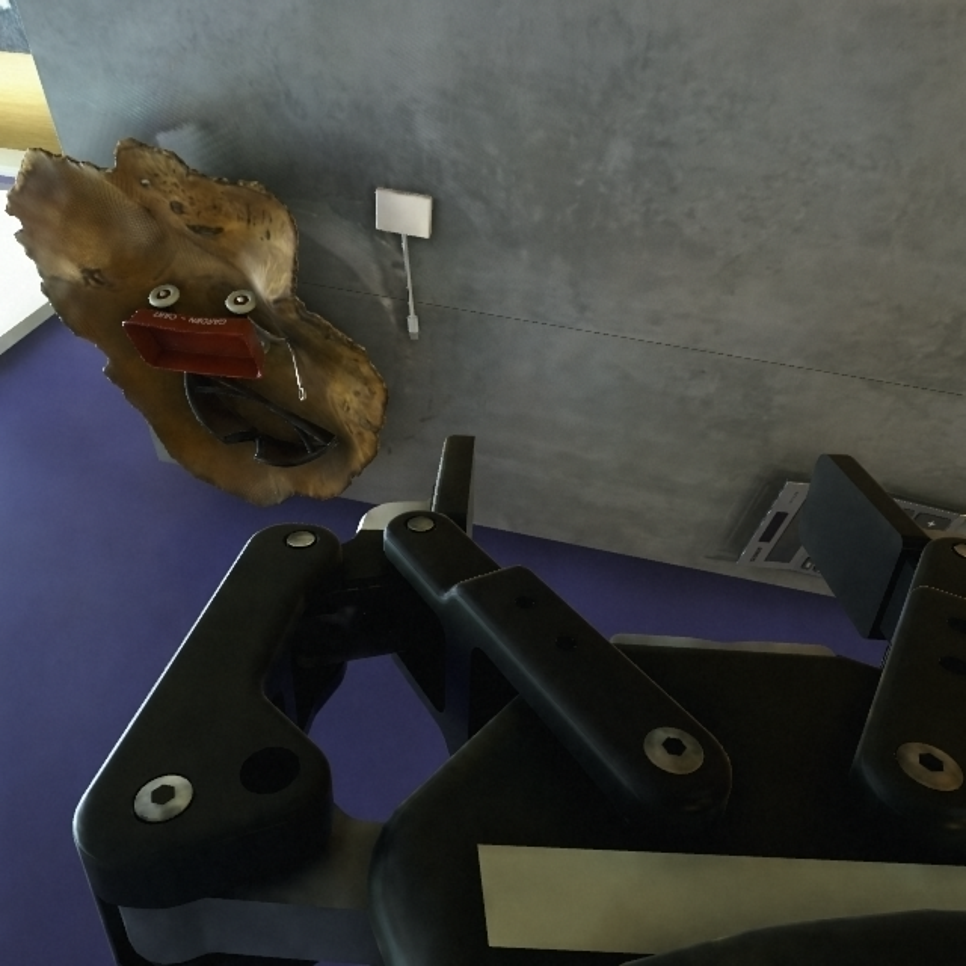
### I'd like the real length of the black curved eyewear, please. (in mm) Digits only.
122

